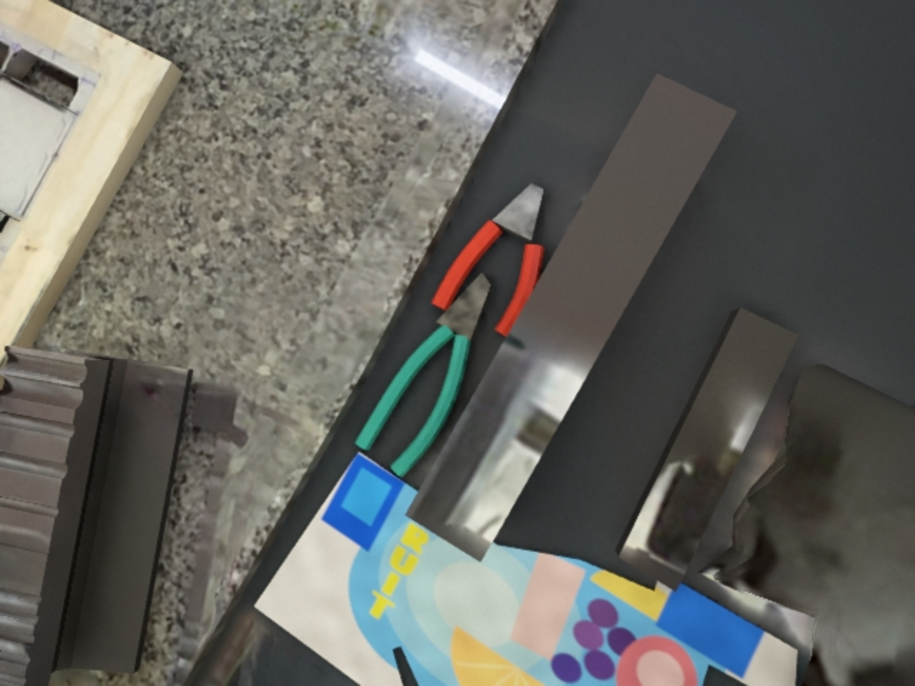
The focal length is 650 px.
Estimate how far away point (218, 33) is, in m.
0.544
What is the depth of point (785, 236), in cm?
49.7
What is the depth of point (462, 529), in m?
0.401
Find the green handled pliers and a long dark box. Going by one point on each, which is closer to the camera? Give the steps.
Green handled pliers: pixel (466, 325), depth ~ 50.9 cm
Long dark box: pixel (479, 485), depth ~ 40.2 cm
Comparison: 40.2 < 50.9
Closer to the camera: long dark box
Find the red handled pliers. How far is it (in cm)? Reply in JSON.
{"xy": [525, 206], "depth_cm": 51.0}
